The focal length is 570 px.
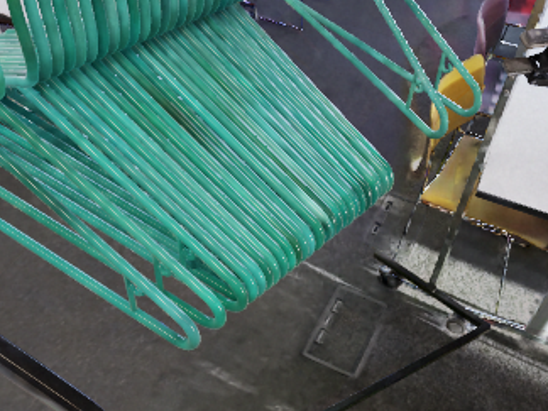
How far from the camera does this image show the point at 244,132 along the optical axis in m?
0.487

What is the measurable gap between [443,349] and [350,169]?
1487 millimetres

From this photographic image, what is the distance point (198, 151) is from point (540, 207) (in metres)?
1.263

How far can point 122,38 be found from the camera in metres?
0.456

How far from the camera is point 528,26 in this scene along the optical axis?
1.288 meters

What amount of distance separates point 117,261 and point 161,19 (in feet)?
0.658

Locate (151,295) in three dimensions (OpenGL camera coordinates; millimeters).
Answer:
(-83, -62, -399)

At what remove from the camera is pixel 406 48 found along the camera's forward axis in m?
0.608

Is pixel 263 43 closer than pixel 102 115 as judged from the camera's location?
No

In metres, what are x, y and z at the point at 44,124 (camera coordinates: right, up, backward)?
(-0.221, 0.078, -0.586)

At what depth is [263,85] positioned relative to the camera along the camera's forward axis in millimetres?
514

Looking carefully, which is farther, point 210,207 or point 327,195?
point 327,195

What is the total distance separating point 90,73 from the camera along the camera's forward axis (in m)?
0.461

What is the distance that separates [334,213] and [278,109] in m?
0.106

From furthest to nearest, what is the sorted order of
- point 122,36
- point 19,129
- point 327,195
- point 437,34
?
point 437,34 → point 327,195 → point 122,36 → point 19,129

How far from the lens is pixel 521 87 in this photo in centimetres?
187.2

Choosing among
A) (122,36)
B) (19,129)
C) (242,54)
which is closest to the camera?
(19,129)

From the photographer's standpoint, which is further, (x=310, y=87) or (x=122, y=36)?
(x=310, y=87)

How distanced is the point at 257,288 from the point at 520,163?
1371mm

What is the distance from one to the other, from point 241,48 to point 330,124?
0.345 ft

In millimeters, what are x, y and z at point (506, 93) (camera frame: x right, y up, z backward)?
(583, 279, -1405)

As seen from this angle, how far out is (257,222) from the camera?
452 millimetres

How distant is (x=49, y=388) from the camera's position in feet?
1.218
